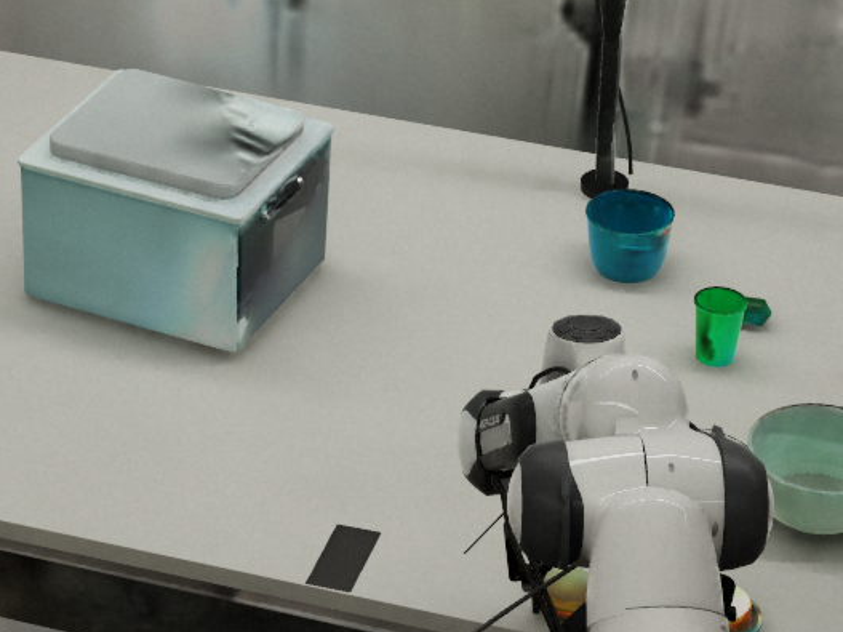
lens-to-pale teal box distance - 11.2 ft
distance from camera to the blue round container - 12.1 ft
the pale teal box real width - 1.3 ft
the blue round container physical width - 0.3 ft
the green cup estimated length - 0.3 ft
